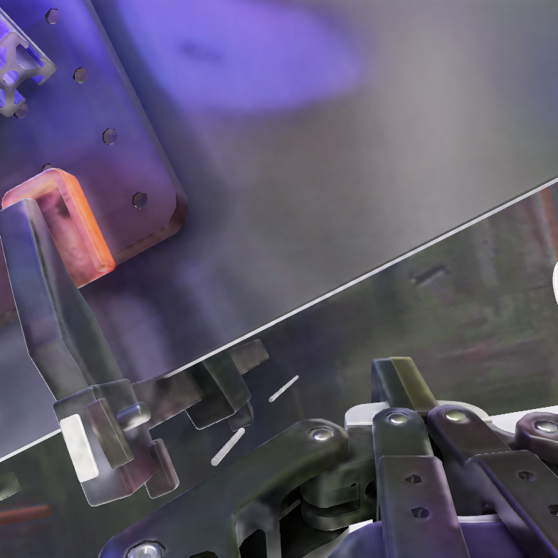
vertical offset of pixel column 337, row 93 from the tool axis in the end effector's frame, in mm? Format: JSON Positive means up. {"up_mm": 93}
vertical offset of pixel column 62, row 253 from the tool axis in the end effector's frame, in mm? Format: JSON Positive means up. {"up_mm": 39}
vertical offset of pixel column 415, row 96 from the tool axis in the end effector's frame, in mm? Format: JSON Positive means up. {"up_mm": 91}
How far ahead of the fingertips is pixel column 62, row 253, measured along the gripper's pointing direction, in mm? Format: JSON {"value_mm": 16}
